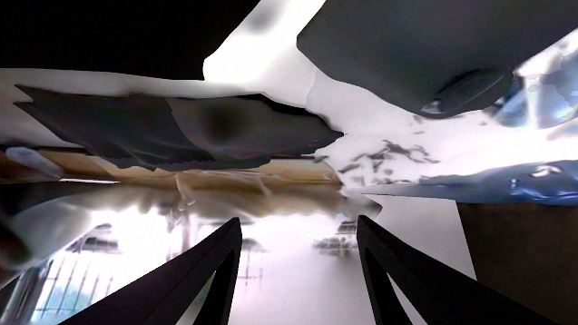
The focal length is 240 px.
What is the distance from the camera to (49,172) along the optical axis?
0.85 metres

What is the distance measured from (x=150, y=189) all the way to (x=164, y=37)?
65.7 centimetres

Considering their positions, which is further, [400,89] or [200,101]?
[200,101]

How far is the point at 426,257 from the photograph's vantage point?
0.07m

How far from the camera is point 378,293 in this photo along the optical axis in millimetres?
91

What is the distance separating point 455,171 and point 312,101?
550mm

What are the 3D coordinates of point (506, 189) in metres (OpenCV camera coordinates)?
(0.831, 0.102, 0.901)

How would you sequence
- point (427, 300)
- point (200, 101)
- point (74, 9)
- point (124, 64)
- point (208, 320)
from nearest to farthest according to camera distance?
point (427, 300) < point (208, 320) < point (74, 9) < point (124, 64) < point (200, 101)

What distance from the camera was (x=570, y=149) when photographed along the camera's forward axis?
0.65m

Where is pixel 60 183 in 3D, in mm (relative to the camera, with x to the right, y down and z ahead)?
(-828, 77, 852)

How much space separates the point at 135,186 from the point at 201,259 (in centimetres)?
98.6

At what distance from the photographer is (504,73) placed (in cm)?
40.2

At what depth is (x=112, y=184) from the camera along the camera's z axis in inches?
34.60

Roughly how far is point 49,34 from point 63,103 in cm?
22.4

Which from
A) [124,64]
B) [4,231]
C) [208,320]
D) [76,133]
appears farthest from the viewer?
[4,231]

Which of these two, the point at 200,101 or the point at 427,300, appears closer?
the point at 427,300

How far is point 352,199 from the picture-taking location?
90.6 cm

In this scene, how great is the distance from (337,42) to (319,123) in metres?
0.22

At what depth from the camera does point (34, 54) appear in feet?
1.44

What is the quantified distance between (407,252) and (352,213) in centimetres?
88.5

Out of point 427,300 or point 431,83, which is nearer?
point 427,300

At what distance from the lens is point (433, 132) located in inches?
23.25

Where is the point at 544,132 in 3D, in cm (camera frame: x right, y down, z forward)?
(61.9, -7.1, 57.1)
